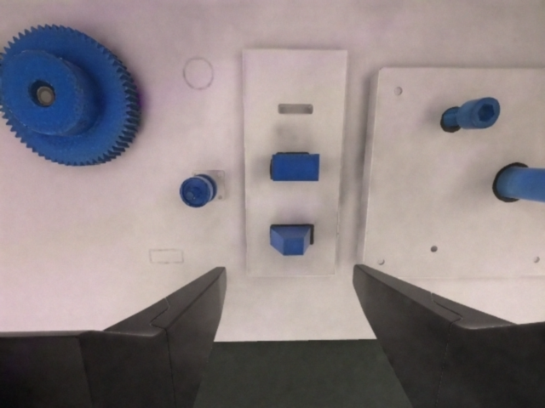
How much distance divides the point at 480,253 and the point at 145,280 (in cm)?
19.6

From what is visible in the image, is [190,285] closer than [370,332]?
Yes

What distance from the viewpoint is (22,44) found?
104mm

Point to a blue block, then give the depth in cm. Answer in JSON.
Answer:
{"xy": [296, 246], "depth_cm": 11.0}

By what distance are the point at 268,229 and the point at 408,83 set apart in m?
0.10

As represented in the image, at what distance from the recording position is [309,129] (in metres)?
0.12

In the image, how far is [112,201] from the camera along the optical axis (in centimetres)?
12.9

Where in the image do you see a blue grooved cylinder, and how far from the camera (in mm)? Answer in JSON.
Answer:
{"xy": [194, 188], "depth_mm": 102}

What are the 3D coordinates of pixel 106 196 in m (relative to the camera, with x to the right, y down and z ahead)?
(-0.092, -0.004, 0.128)

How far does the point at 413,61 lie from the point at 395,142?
0.139ft

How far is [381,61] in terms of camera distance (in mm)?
117

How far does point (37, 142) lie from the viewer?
11.2cm

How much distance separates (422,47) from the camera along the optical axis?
0.12 meters

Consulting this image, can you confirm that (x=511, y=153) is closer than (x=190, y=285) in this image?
No

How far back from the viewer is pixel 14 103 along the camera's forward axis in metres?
0.10

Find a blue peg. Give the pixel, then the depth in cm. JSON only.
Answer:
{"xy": [515, 184], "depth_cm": 11.4}

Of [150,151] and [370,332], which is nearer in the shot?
[150,151]

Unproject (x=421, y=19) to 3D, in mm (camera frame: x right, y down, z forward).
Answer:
(74, -92, 114)

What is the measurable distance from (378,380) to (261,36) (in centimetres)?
23.2

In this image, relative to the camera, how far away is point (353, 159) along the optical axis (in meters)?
0.13
